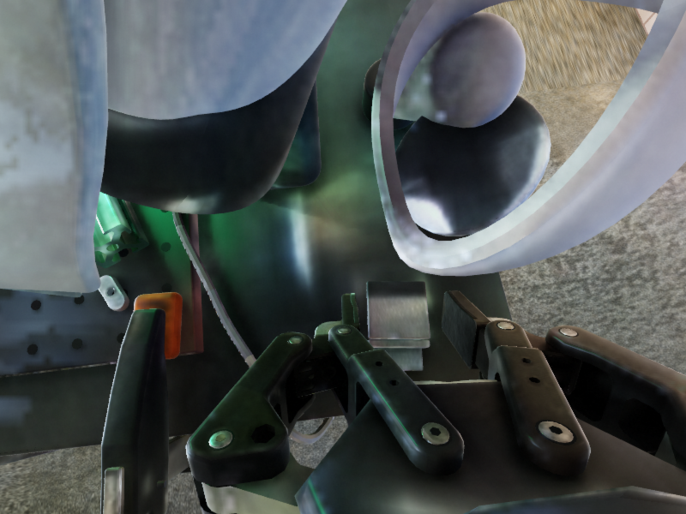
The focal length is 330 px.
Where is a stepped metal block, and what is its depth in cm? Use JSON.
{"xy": [388, 320], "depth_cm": 17.2}
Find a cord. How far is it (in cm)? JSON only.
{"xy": [243, 350], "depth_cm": 16.3}
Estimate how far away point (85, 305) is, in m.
0.185
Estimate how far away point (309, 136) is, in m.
0.162
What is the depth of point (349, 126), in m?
0.218
